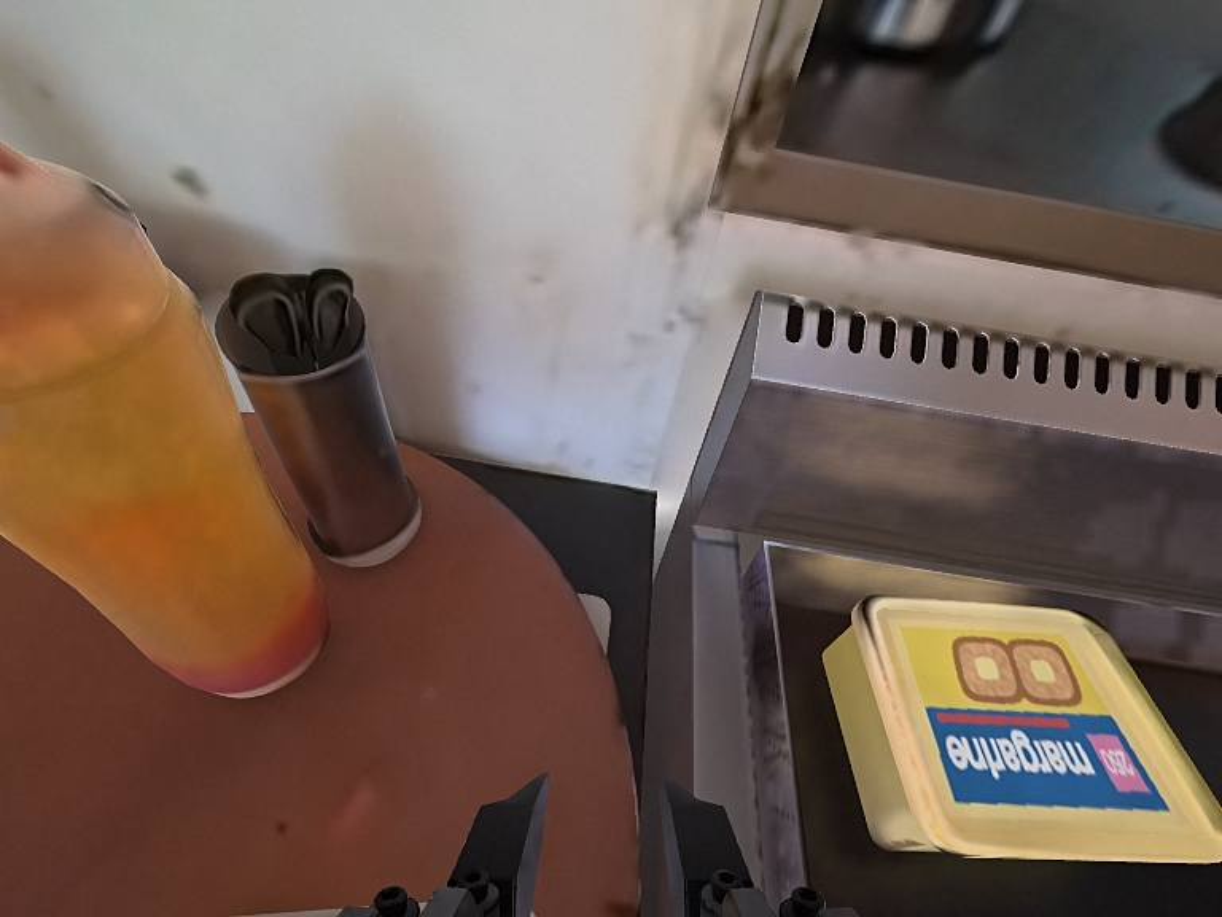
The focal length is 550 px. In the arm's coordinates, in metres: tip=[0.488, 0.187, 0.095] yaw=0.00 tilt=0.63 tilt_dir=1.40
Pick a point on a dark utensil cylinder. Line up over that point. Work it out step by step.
Dark utensil cylinder: at (360, 492)
Spot straight below the gripper: (566, 866)
Gap right in the image: about -0.138 m
Gap up in the image: about 0.170 m
Image right, in the arm's axes = (cos(yaw), sin(yaw)) = (cos(0.00), sin(0.00)) = (1.000, 0.000)
Image up, in the arm's axes = (-sin(yaw), cos(yaw)) = (0.000, 1.000)
Move = gap right * image right + gap up * image up = -0.138 * (1.000, 0.000) + 0.170 * (0.000, 1.000) = (-0.138, 0.170) m
Target = tip + move = (0.488, 0.187) + (-0.138, 0.170) = (0.350, 0.357) m
Distance to move = sqrt((-0.138)^2 + 0.170^2) = 0.219 m
Lined up before the move (within 0.02 m)? 0.219 >= 0.02, so no
